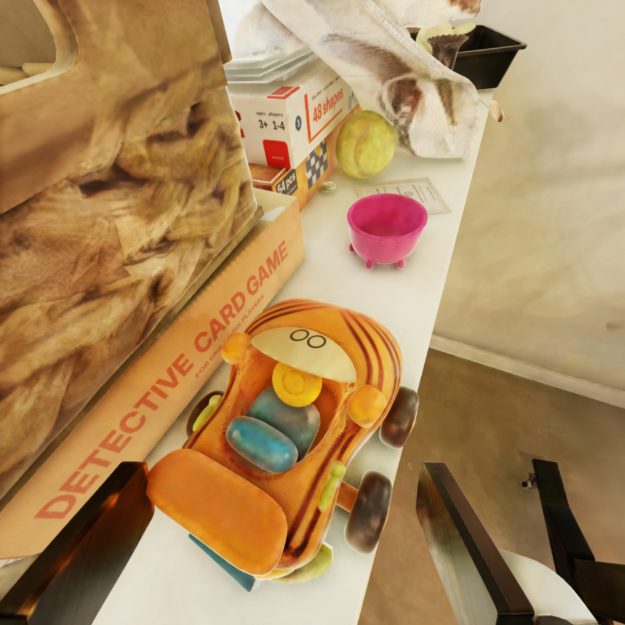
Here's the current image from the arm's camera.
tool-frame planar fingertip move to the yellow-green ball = Right 7.0 centimetres, up 15.8 centimetres.
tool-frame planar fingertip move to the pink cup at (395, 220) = Right 7.9 centimetres, up 9.2 centimetres.
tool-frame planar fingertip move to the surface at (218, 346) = Left 5.0 centimetres, up 1.1 centimetres.
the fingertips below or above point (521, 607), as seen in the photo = Above.
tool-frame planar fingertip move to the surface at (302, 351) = Right 0.5 centimetres, up 3.5 centimetres.
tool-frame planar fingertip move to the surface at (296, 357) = Right 0.3 centimetres, up 3.4 centimetres.
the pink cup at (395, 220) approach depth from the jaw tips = 16.2 centimetres.
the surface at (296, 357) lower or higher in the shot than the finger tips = Higher.
